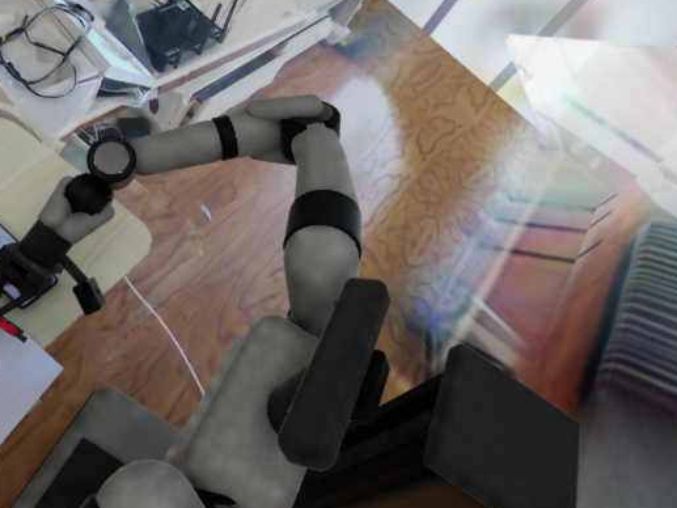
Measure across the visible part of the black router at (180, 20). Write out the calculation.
True size ≈ 19.8 cm
Endpoints: (159, 6), (215, 44)
Apparent size = √((215 - 159)² + (44 - 6)²) = 68 px
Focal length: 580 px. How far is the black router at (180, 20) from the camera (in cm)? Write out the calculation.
Distance = focal length × true size / apparent size = 580 × 19.8 / 68 = 168.9 cm
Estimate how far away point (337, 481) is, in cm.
56.6
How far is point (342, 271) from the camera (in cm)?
60.3
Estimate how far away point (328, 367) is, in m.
0.47
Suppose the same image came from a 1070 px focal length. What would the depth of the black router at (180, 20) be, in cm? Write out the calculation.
Distance = focal length × true size / apparent size = 1070 × 19.8 / 68 = 311.6 cm
